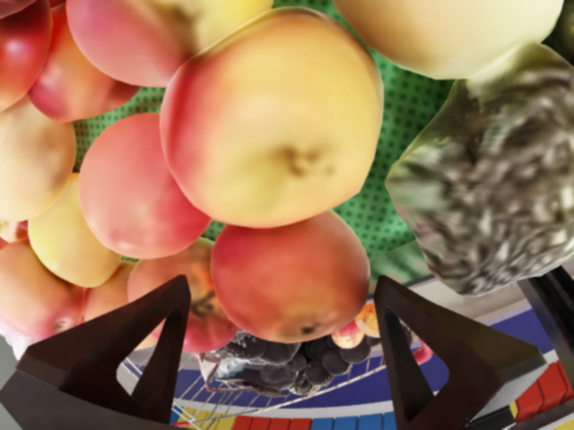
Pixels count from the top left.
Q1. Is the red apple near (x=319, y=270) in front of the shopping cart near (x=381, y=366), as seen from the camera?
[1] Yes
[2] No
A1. 1

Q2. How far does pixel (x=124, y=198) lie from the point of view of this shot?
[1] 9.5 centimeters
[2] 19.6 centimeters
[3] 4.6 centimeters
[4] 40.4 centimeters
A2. 1

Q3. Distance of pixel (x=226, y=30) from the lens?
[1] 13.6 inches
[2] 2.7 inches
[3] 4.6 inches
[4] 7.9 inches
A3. 2

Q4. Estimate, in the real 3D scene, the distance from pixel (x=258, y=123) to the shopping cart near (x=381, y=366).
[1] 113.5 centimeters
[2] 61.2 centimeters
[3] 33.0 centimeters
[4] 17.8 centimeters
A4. 2

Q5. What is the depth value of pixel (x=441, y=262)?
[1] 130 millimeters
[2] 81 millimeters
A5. 2

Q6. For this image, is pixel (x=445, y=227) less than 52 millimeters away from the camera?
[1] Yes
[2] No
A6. 2

